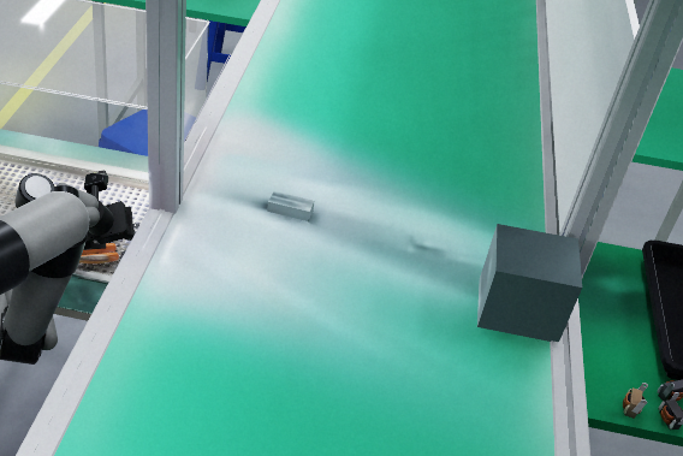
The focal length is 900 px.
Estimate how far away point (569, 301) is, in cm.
108.2
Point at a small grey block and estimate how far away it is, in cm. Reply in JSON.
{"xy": [279, 200], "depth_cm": 127.9}
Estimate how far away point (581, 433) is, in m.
1.017
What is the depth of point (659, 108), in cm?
258.0
